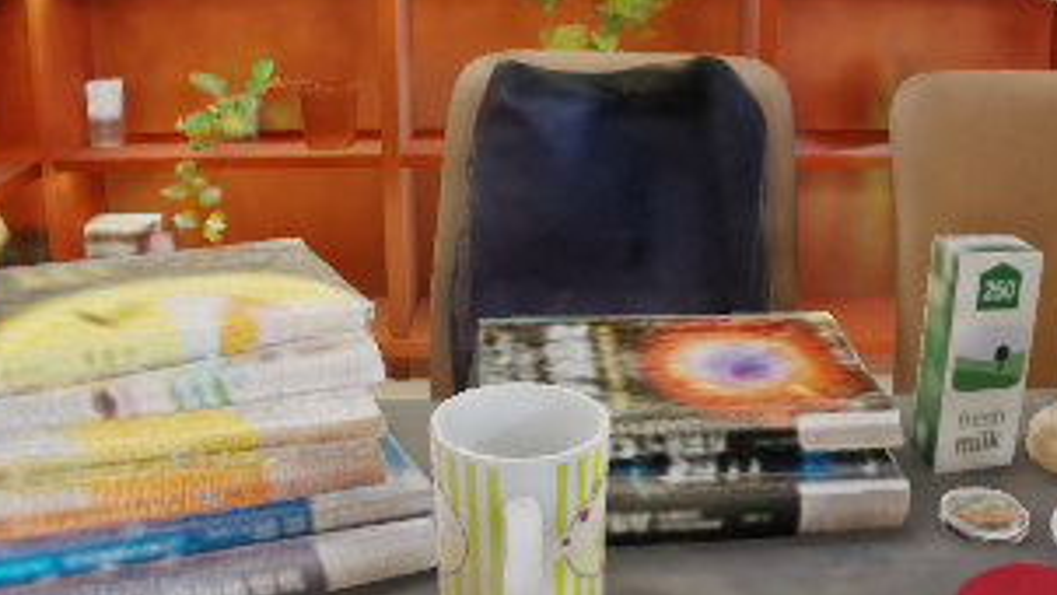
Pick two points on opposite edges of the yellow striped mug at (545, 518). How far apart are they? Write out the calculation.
Actual size ≈ 7.2 cm
Edges: (438, 518), (605, 518)
Apparent size = 605 - 438 = 167 px
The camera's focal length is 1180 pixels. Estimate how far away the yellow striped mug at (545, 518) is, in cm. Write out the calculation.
Distance from the camera = focal length · actual size / apparent size = 1180 · 7.2 / 167 = 50.9 cm
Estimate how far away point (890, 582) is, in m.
0.535
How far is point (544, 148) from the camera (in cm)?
121.3
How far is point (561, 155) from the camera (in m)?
1.207
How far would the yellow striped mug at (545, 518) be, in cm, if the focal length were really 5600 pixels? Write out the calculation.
Distance from the camera = focal length · actual size / apparent size = 5600 · 7.2 / 167 = 241.4 cm
